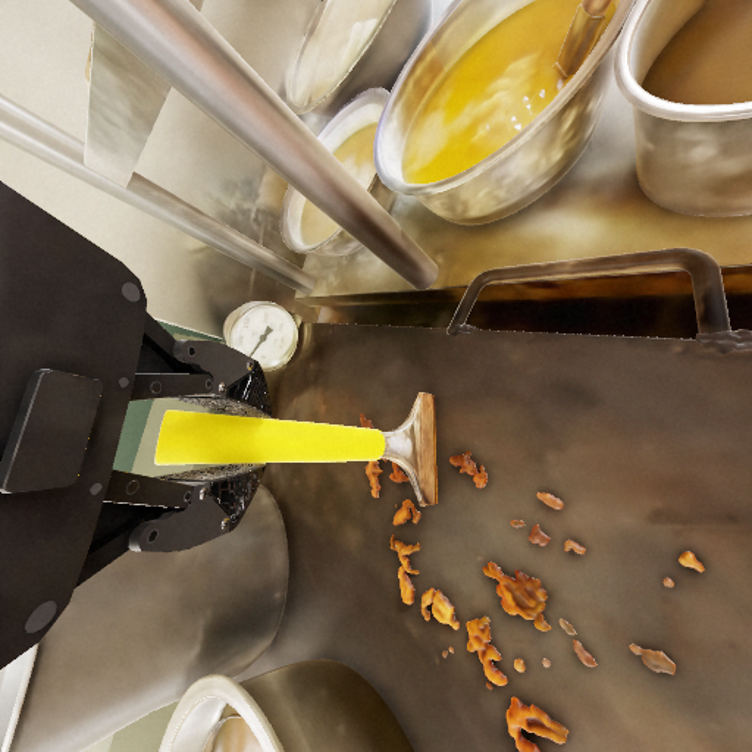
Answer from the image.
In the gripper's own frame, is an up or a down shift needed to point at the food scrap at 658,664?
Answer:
down
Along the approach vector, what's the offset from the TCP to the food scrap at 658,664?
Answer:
0.013 metres
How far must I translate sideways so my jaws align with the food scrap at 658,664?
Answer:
right 0.234 metres
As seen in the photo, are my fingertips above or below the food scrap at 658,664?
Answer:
above
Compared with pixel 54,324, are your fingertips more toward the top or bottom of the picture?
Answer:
bottom
